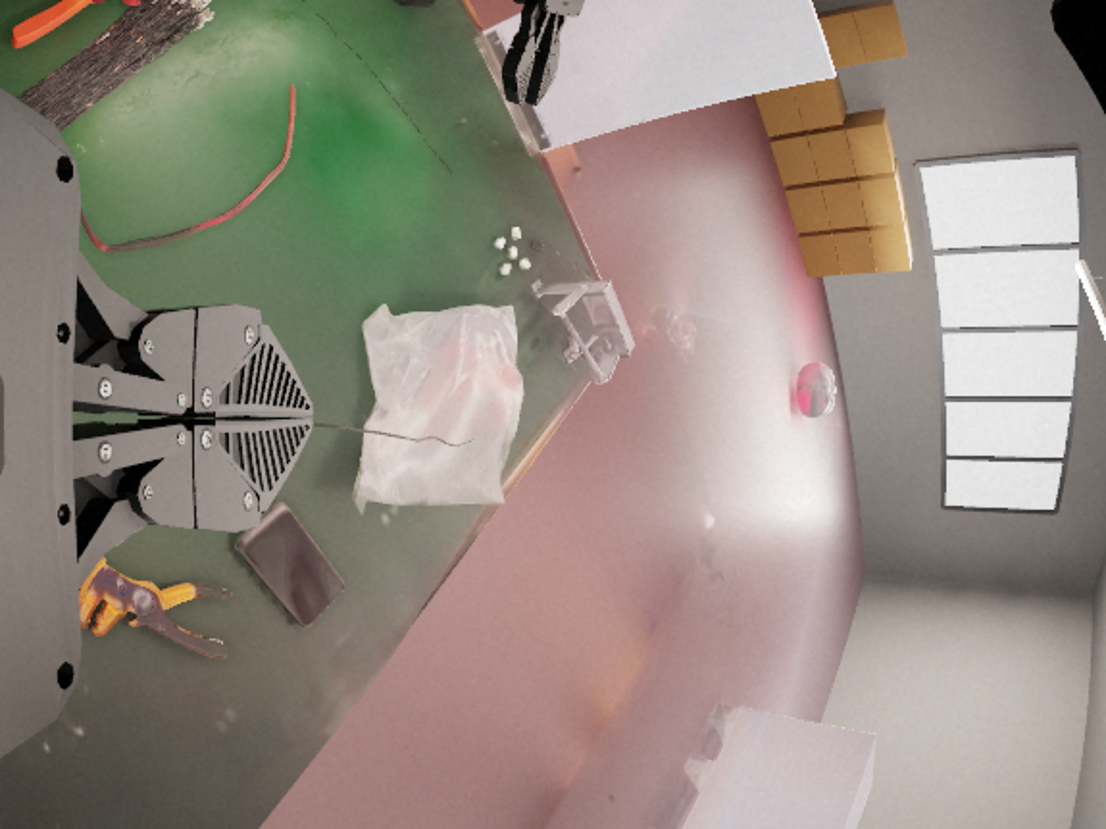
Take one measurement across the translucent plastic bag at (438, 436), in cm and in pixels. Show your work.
Actual size ≈ 25.0 cm
Opposite edges: (435, 505), (444, 310)
Size in the image = √((444 - 435)² + (505 - 310)²) = 195 px
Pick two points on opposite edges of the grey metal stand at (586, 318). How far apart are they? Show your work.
Actual size ≈ 15.7 cm
Opposite edges: (568, 280), (612, 372)
Size in the image = √((612 - 568)² + (372 - 280)²) = 102 px
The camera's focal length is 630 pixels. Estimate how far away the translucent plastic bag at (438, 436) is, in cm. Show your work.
Distance from the camera = focal length × actual size / size in the image = 630 × 25.0 / 195 = 80.8 cm
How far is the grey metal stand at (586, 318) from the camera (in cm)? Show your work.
Distance from the camera = focal length × actual size / size in the image = 630 × 15.7 / 102 = 97.0 cm
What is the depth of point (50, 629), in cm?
6.2
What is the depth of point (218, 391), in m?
0.14
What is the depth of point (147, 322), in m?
0.11
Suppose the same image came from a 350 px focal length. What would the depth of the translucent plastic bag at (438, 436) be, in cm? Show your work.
Distance from the camera = focal length × actual size / size in the image = 350 × 25.0 / 195 = 44.9 cm
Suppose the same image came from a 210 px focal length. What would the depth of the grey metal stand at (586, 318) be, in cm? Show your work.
Distance from the camera = focal length × actual size / size in the image = 210 × 15.7 / 102 = 32.3 cm
